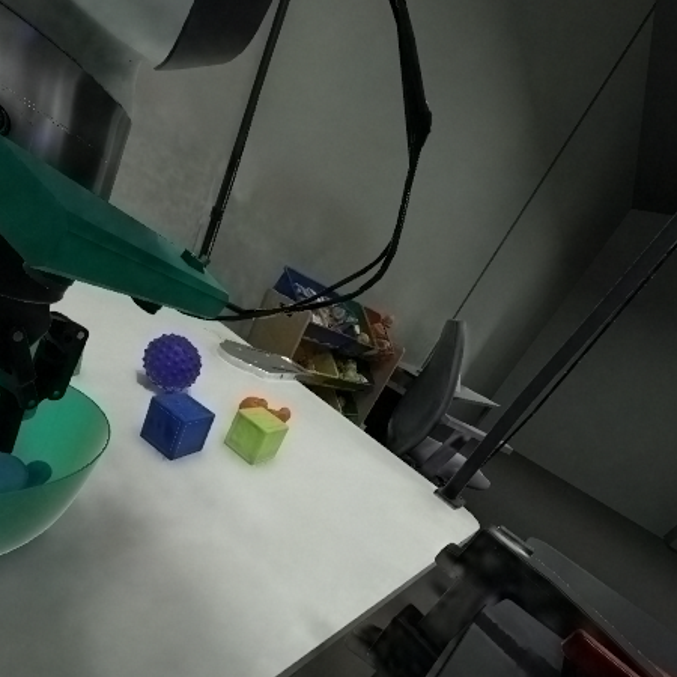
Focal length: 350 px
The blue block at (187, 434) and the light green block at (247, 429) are 8.6 cm apart.
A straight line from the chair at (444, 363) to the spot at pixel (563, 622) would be 142.2 cm long.
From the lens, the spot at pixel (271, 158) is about 155.6 cm away.
